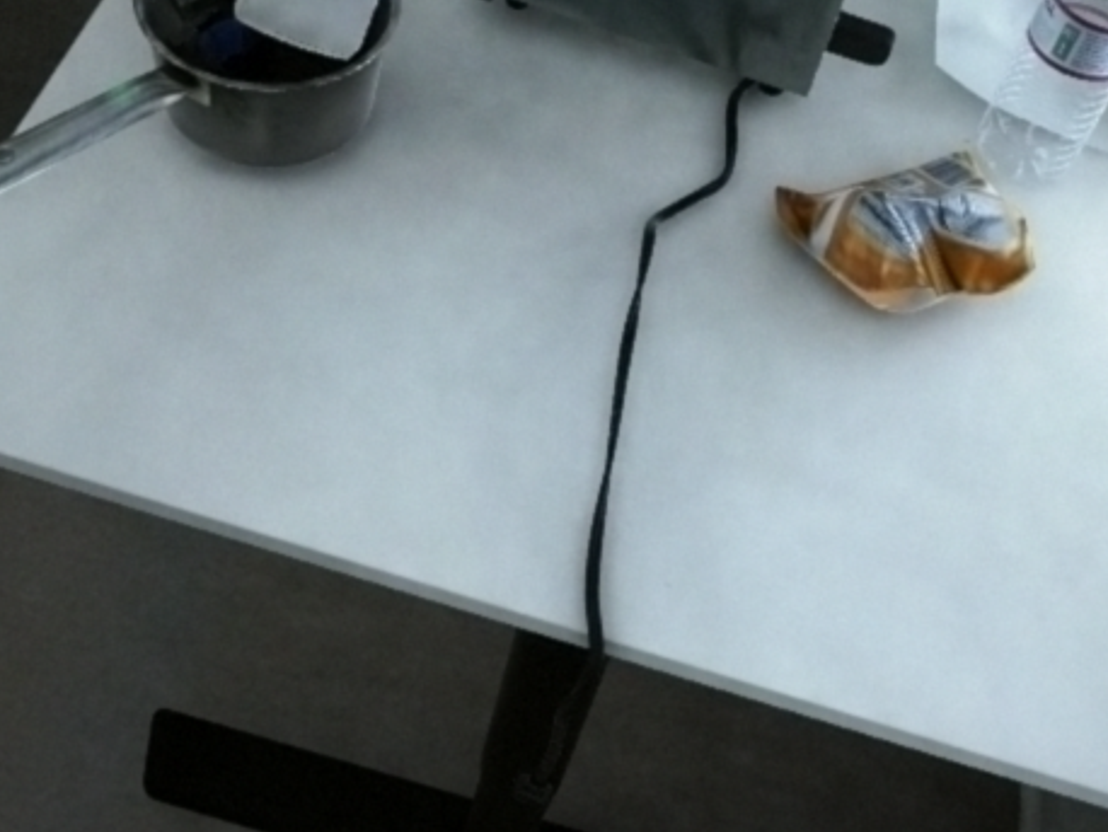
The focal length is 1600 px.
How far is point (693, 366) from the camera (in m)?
0.908
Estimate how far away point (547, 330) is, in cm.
91.3
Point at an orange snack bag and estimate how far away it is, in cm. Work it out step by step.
Location: (915, 223)
Edge pixels: (813, 255), (1023, 214)
Apparent size = √((1023 − 813)² + (255 − 214)²) = 214 px
True size ≈ 12.3 cm
Distance = focal length × true size ÷ apparent size = 1600 × 12.3 ÷ 214 = 92.0 cm
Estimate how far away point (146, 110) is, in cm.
87.4
